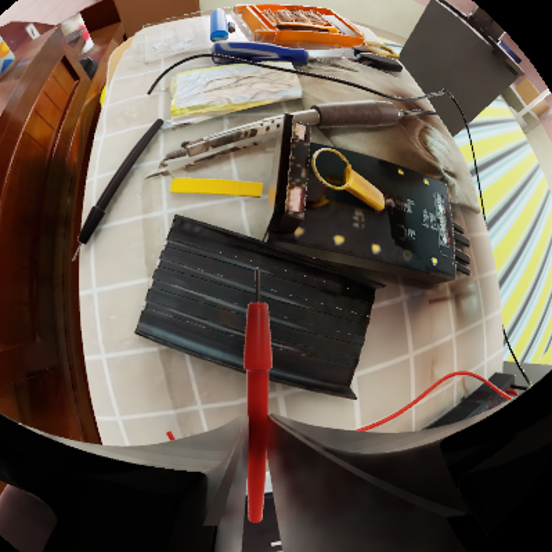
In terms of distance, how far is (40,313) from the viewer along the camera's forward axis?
20.8cm

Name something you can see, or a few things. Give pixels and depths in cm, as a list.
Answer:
- orange tool case [270, 36]: 15.5 cm
- red test probe [256, 324]: 8.1 cm
- black circuit board [336, 181]: 12.9 cm
- soldering iron [386, 114]: 14.8 cm

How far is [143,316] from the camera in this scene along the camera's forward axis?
117 millimetres

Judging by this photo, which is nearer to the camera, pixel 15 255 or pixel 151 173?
pixel 151 173

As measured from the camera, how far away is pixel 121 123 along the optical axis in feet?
0.44

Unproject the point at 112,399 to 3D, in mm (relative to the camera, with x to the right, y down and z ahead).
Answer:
(-93, 73, 108)

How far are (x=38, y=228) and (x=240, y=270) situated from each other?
0.32 metres

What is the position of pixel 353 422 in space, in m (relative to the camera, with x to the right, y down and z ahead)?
(0.051, 0.090, 0.130)

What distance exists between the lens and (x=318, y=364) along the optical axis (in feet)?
0.42

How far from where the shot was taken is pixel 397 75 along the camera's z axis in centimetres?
19.6

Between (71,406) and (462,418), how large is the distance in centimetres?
44.1

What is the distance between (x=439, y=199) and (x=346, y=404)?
0.15 m

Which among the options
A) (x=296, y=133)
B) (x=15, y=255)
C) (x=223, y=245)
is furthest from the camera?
(x=15, y=255)

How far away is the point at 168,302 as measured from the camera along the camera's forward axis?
0.12 metres

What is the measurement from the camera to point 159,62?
15.0cm

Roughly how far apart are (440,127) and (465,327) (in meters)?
0.18

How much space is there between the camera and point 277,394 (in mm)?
125

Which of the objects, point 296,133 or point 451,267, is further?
point 451,267
